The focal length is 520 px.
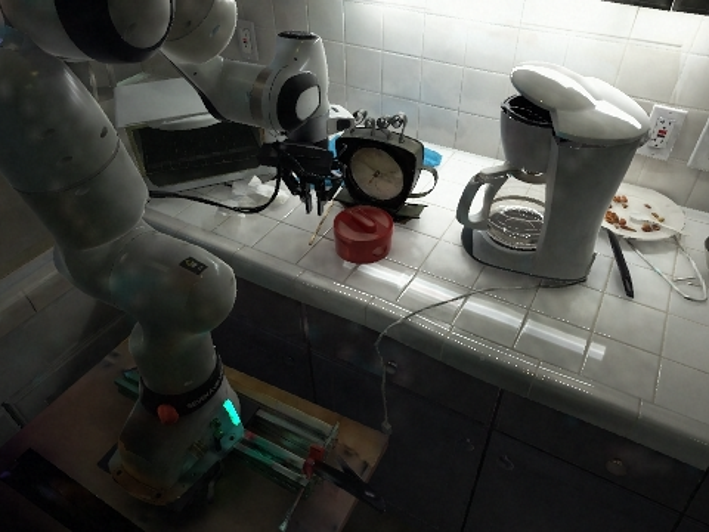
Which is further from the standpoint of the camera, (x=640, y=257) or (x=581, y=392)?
(x=640, y=257)

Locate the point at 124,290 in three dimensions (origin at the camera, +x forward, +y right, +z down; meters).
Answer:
(0.620, -0.272, 0.029)

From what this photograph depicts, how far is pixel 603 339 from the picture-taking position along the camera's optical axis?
2.874 feet

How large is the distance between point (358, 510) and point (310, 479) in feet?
2.892

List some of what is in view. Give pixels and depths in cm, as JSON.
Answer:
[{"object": "white plate", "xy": [644, 194], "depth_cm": 115.9}, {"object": "glass coffee carafe", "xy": [511, 185], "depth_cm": 92.3}, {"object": "white coffee maker", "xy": [581, 178], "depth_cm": 80.4}, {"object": "red round container", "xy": [358, 237], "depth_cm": 100.8}]

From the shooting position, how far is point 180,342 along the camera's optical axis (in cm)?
67.3

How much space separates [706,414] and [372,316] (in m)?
0.545

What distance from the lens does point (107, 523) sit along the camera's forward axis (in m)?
0.762

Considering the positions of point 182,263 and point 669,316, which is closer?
point 182,263

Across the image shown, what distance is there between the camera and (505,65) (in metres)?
1.170

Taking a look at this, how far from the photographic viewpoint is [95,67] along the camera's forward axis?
5.458 feet

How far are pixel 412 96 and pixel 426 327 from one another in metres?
0.700

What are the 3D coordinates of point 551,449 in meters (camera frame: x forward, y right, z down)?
(0.919, 0.355, 0.331)

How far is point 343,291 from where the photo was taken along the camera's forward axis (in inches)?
38.34

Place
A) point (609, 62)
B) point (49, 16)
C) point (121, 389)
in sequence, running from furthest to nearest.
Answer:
point (609, 62), point (121, 389), point (49, 16)

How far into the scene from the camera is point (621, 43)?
102.8 cm

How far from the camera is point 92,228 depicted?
53.5 cm

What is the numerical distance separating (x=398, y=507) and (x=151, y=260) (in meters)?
1.097
